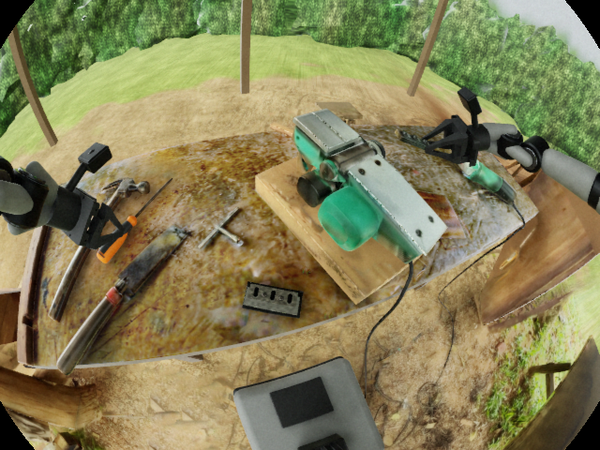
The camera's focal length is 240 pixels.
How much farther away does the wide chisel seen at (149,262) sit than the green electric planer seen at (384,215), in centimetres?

4.9 centimeters

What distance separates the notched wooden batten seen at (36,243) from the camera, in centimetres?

30.2 centimeters

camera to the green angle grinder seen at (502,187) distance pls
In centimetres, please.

56.1 centimeters

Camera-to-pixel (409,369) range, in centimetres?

96.2 centimeters

